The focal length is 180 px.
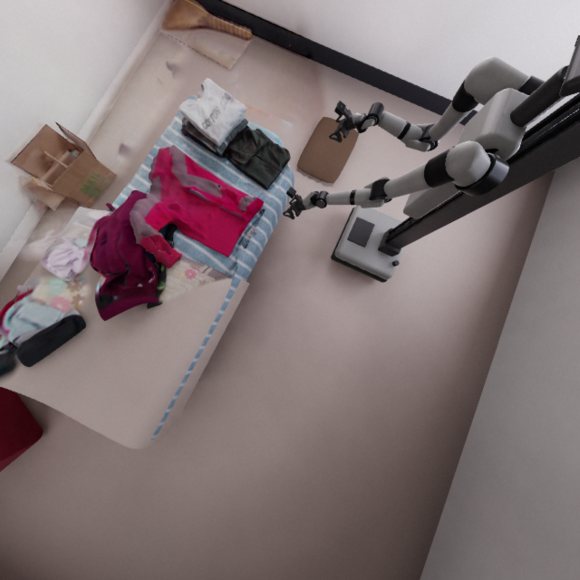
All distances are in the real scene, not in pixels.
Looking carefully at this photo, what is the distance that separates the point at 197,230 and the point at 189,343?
2.156 feet

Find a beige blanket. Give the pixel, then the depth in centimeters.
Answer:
(131,401), 94.2 centimeters

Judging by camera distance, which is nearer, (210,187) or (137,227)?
(137,227)

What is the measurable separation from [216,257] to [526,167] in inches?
50.84

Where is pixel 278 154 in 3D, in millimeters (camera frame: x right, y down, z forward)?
(-69, -829, 1077)

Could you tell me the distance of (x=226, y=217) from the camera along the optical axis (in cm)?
106.6

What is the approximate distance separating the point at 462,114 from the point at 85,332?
1999mm

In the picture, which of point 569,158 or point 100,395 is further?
point 100,395

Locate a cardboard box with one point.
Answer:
(87,177)

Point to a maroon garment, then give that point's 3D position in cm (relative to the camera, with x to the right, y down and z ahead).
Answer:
(113, 290), at (-88.5, 0.2, 88.4)

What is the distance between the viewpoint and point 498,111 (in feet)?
1.633

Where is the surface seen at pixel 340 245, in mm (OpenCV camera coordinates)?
(384, -343, 1345)

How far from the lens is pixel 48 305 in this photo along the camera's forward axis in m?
0.946

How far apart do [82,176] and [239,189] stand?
136.4 centimetres

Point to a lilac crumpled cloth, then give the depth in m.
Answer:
[62, 257], 0.927 m

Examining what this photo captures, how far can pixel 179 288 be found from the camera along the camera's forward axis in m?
1.001

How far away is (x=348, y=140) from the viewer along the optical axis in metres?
1.593

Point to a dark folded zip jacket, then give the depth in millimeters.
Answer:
(269, 164), 1084 millimeters

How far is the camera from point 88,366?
0.954 metres

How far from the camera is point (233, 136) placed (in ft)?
3.490

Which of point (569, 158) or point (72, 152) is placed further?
point (72, 152)

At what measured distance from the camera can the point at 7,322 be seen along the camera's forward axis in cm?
92.3
